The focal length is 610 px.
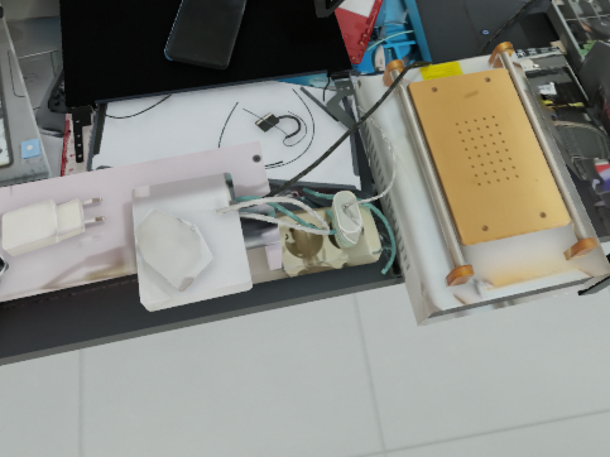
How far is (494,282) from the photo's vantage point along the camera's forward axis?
0.60 m

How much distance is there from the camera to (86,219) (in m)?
0.57

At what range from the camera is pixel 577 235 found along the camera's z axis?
0.58m

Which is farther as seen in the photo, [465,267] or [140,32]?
[140,32]

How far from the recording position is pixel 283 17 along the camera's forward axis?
75.7 centimetres

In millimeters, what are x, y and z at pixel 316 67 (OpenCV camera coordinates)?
(16, -198, 729)

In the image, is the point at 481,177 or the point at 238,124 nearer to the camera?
the point at 481,177

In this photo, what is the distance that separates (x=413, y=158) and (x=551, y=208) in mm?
146

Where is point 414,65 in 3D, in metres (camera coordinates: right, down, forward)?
(0.123, -0.182, 0.656)

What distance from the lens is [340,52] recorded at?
2.430 ft

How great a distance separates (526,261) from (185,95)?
0.42 metres

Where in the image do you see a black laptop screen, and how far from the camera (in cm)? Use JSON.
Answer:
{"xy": [142, 0], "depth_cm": 75.2}

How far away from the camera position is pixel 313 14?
76.2 centimetres

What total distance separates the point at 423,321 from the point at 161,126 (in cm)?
36.1

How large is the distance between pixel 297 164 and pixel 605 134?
0.38 m

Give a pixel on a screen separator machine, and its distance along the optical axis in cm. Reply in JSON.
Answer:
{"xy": [500, 157], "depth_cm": 60.7}

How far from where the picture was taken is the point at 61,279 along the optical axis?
0.55 m

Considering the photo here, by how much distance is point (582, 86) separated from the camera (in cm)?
75.1
